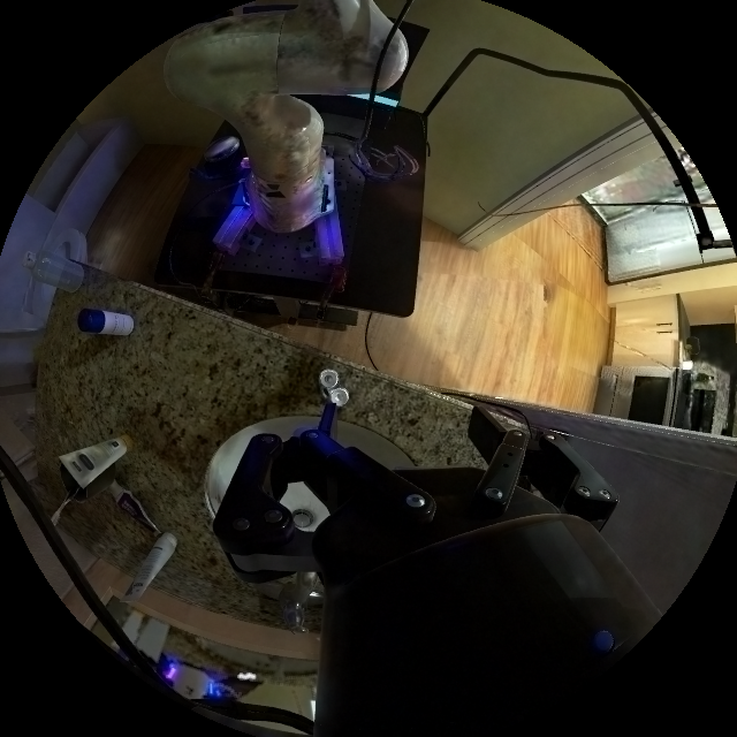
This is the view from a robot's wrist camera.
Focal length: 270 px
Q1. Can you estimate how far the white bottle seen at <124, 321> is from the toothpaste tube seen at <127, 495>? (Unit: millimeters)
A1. 327 mm

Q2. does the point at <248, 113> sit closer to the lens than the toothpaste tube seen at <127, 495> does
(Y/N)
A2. Y

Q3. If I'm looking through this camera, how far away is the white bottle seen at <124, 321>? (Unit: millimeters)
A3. 305 mm

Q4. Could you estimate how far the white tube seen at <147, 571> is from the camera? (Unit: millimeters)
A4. 229 mm

